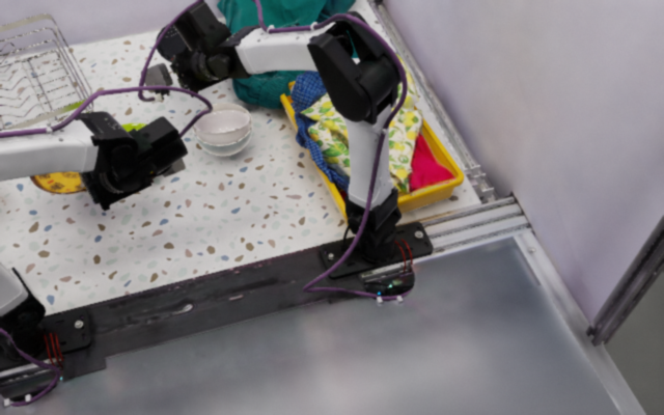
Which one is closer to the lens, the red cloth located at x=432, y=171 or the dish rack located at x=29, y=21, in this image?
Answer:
The red cloth
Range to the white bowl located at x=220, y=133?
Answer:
127.9 cm
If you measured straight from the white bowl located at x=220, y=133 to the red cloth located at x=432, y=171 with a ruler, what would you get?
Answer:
40.5 cm
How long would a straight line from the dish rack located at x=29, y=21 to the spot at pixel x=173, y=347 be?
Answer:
81.7 cm
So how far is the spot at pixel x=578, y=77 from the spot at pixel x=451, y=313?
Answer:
43.5 cm
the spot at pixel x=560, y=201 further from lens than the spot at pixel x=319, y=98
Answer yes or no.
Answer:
No
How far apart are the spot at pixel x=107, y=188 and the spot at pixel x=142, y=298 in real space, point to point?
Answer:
22.0 cm
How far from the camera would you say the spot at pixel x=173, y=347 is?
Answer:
110.6 cm
